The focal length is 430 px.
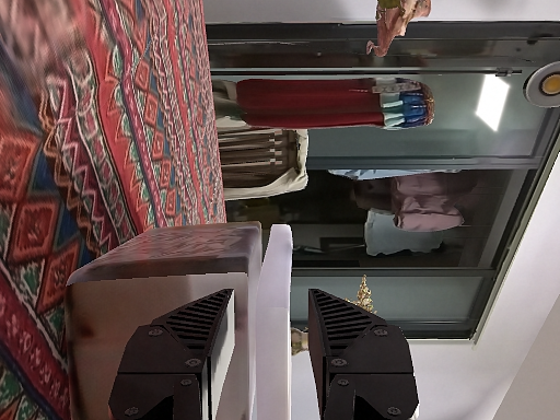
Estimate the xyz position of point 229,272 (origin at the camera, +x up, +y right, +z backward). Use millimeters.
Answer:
(-34, -27, -232)

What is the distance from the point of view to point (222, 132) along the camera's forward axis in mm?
1740

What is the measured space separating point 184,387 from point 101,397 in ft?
0.505

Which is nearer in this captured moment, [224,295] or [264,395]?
[224,295]

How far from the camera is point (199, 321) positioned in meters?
0.160

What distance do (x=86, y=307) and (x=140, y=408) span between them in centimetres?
14.4

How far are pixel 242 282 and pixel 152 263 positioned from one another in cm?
5.2

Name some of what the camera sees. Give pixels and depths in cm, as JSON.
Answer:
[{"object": "chair", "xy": [288, 162], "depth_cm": 190.3}, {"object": "artificial flowers", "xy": [387, 30], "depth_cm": 63.1}]

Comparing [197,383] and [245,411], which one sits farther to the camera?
[245,411]

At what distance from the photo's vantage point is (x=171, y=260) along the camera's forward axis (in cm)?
24.1

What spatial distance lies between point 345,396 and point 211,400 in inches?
1.84

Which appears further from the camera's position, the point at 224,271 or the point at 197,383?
the point at 224,271

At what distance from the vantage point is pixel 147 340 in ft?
0.469

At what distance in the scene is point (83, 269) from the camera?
23.8 centimetres

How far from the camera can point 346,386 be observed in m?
0.113

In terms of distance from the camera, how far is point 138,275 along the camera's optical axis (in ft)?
0.763

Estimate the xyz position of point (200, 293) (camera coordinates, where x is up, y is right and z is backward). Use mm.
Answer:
(-44, -42, -230)

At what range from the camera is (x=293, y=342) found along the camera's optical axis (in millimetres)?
1003
